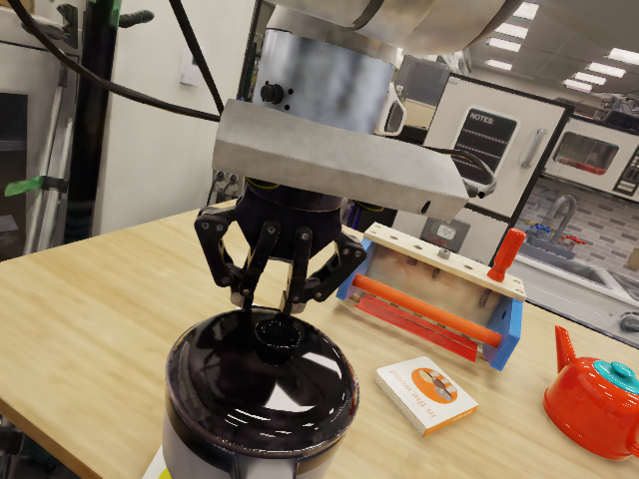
> Can you tell how far the white book seen at [415, 394] is from the camera (centimetres)? Reply in plain English.
45.9 centimeters or so.
> camera to the red teapot seen at [605, 416] distance pls
[centimetres] Reply in plain English.
About 45.7 centimeters.
> Measure the spot at pixel [306, 405] to the spot at pixel [267, 239], straight line. [centimetres] Reply in plain English.
They're about 11.9 centimeters apart.
